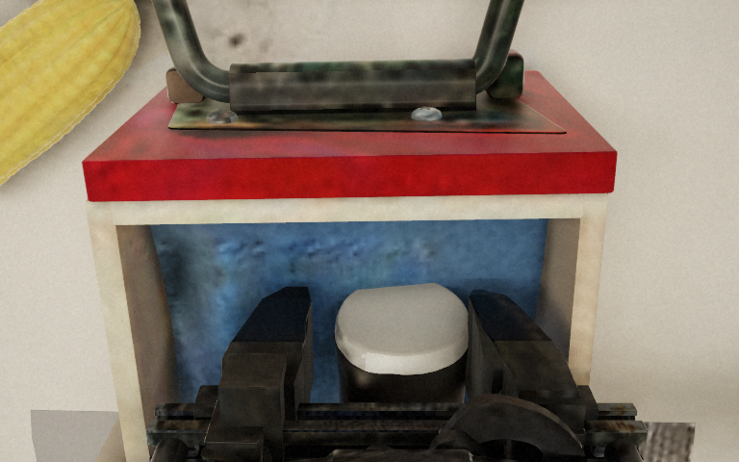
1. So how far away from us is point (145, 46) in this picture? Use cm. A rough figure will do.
25 cm
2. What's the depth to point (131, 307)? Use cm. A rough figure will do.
19 cm
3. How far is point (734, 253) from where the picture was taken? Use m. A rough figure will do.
0.27 m
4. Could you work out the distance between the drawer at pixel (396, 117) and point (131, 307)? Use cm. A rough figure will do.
8 cm
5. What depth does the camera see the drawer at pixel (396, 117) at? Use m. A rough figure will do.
0.20 m
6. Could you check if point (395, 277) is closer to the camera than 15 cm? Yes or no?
no
